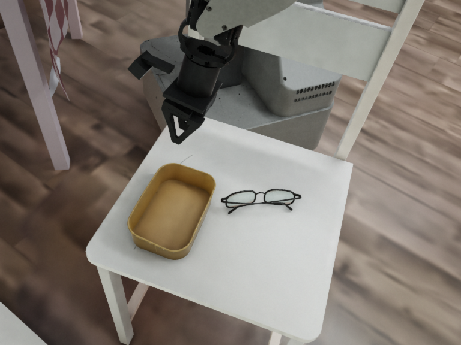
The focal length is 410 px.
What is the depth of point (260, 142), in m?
0.882
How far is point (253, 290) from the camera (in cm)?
66.6
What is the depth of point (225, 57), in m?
0.610
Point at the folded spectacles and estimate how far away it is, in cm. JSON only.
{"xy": [282, 199], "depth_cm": 77.1}
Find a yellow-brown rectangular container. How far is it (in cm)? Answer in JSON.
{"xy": [182, 205], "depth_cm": 74.9}
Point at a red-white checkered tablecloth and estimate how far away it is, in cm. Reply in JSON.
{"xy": [56, 35], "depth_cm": 105.8}
